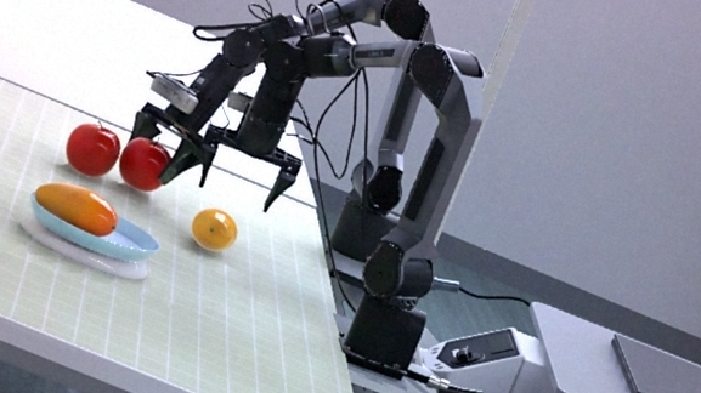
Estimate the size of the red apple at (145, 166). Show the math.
True size ≈ 7.9 cm
Edges: (145, 138), (145, 191)
Size in the image = 191 - 138 = 53 px
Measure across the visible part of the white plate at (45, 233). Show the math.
True size ≈ 18.0 cm
Edges: (21, 224), (149, 274)
Size in the image = √((149 - 21)² + (274 - 224)²) = 137 px
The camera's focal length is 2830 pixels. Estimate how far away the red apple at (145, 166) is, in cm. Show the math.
Depth = focal length · true size / size in the image = 2830 · 7.9 / 53 = 421.8 cm
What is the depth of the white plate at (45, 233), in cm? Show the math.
Depth = focal length · true size / size in the image = 2830 · 18.0 / 137 = 371.8 cm
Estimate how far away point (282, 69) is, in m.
3.92
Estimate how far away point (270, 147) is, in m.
3.99
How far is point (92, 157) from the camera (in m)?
4.18
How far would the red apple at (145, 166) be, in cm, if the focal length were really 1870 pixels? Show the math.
Depth = focal length · true size / size in the image = 1870 · 7.9 / 53 = 278.7 cm
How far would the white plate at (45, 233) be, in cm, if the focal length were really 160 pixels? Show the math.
Depth = focal length · true size / size in the image = 160 · 18.0 / 137 = 21.0 cm
